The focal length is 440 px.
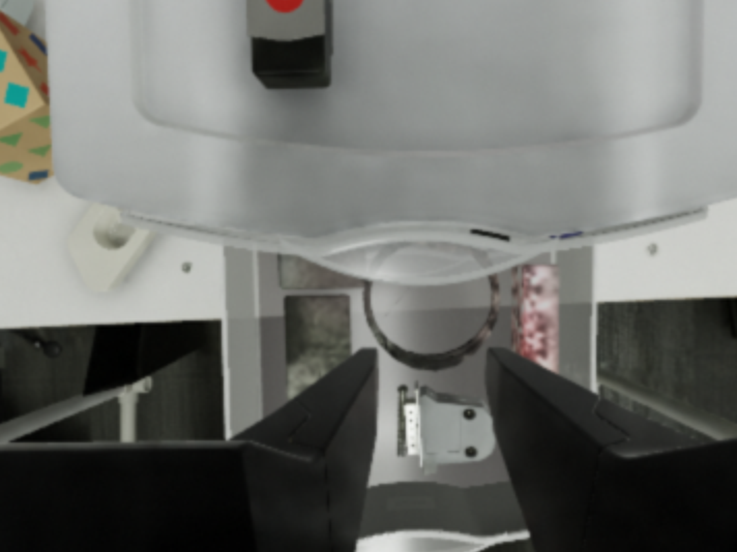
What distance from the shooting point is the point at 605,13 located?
4.34 inches

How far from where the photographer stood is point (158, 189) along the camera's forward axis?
0.112 metres

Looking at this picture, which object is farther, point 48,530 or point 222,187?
point 222,187

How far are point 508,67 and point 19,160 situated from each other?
0.889 feet

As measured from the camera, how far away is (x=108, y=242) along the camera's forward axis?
0.285 metres

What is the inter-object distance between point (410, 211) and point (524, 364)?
0.046 metres

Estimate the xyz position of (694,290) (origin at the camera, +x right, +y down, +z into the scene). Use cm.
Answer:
(21.8, 1.1, 27.4)

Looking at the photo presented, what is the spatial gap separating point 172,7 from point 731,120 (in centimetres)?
14.1

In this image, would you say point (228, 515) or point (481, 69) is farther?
point (481, 69)

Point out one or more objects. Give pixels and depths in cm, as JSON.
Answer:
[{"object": "grey plug", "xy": [460, 428], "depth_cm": 19.8}]

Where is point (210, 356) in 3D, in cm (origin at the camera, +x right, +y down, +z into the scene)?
(-38.7, 21.1, 114.8)

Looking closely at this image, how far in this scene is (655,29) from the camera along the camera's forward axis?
0.360ft

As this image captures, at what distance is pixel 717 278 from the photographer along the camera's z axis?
10.74 inches

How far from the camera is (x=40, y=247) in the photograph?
11.63 inches

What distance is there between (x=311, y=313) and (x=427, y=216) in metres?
0.119

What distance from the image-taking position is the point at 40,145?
0.261 meters

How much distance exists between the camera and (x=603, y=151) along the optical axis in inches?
4.23
